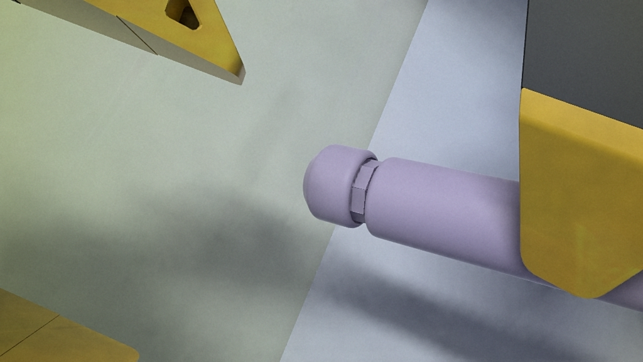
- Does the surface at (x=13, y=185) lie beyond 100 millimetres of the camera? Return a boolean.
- true
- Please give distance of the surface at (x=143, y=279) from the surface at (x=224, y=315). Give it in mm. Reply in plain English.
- The actual distance between the surface at (x=143, y=279) and the surface at (x=224, y=315) is close to 47 millimetres.
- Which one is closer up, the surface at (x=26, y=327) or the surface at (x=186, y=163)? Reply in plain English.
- When the surface at (x=26, y=327) and the surface at (x=186, y=163) are compared by distance to the camera, the closer is the surface at (x=26, y=327).
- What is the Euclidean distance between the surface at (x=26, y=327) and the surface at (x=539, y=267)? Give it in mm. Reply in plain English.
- Between the surface at (x=26, y=327) and the surface at (x=539, y=267), the distance is 100 millimetres.
